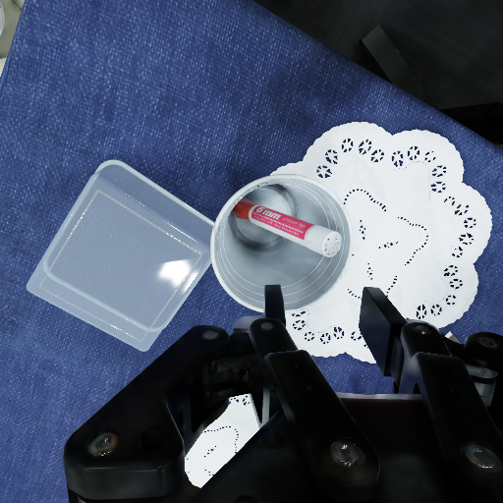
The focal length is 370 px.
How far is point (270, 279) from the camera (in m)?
0.301
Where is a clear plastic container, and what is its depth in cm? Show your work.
Pixel: (114, 225)
Edges: (87, 323), (168, 191)
Span in the image = √((168 - 87)² + (323 - 191)²) = 155 px
Real span ≈ 13.4 cm
Distance from the camera = focal length · real span / span in the image = 370 · 13.4 / 155 = 32.0 cm
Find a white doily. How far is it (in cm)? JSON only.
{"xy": [412, 279], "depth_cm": 39.0}
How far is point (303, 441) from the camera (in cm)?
7.6
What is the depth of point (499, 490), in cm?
6.5
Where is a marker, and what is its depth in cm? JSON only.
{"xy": [326, 242], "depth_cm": 25.5}
